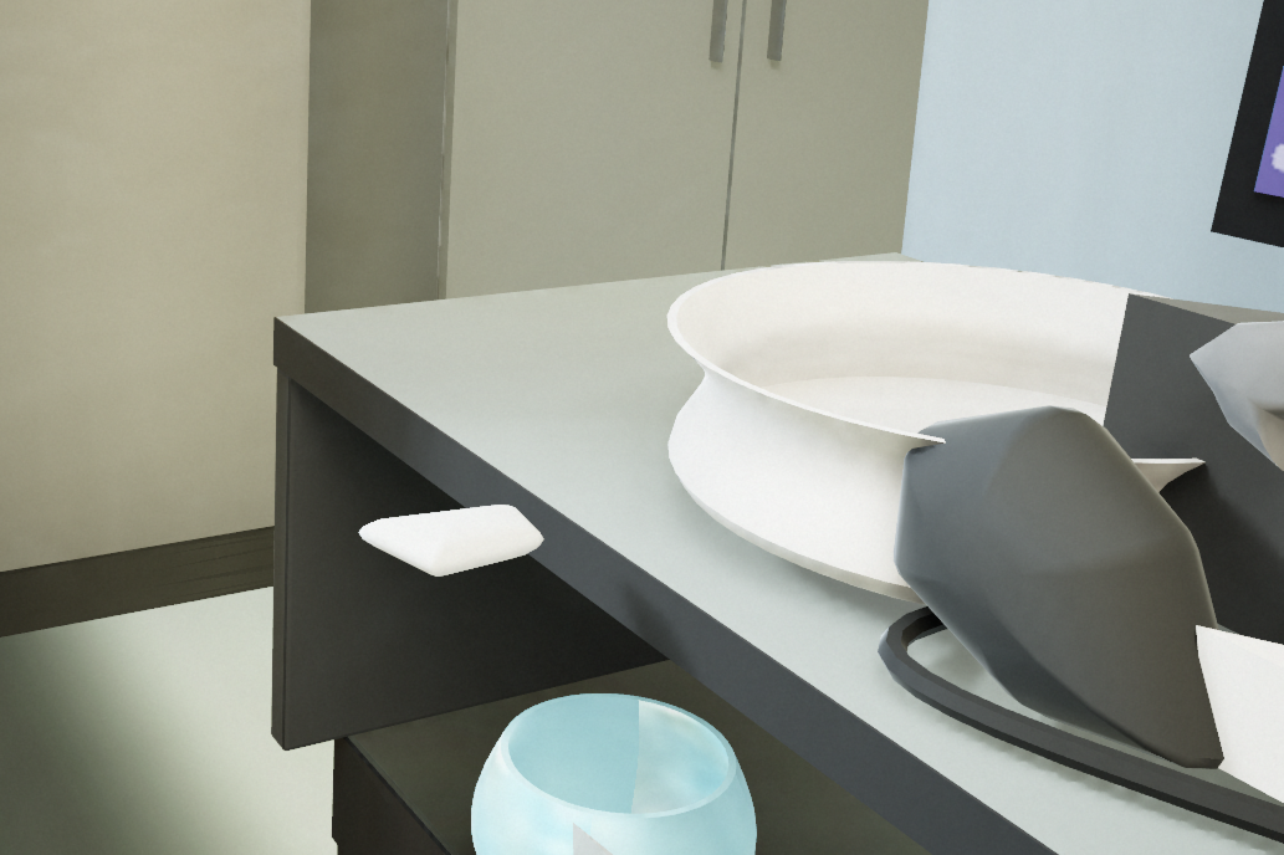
Give me the range from the camera to the white slab located at (x=441, y=544). Use mm. Digits only. 482
How long is the white slab located at (x=441, y=544) please in mm? Digits only. 46
